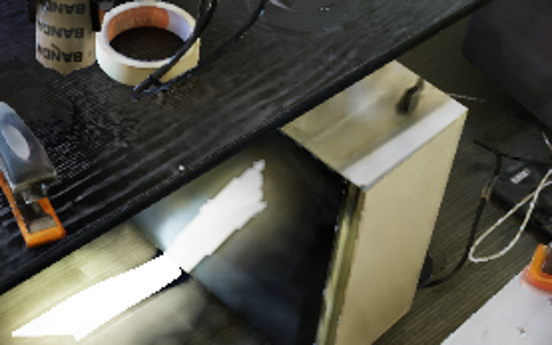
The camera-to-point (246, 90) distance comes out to 1.05 metres.
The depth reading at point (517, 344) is 0.84 metres.
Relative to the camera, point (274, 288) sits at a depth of 1.62 metres.
